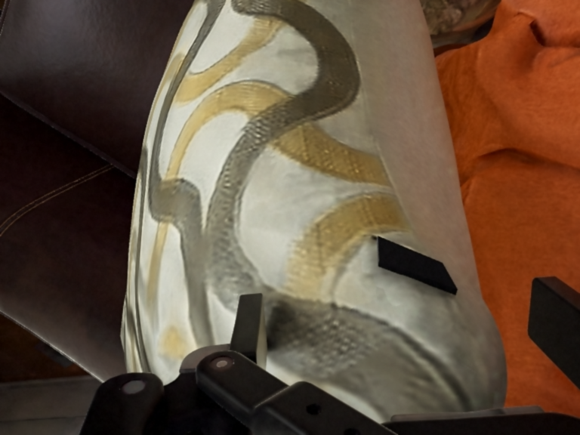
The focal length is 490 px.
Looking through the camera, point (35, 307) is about 52 cm away.
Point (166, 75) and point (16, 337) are 134 cm apart.
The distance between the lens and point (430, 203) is 19 cm.
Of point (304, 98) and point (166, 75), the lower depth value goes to point (304, 98).
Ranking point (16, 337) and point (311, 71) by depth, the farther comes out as point (16, 337).
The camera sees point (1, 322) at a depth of 139 cm.
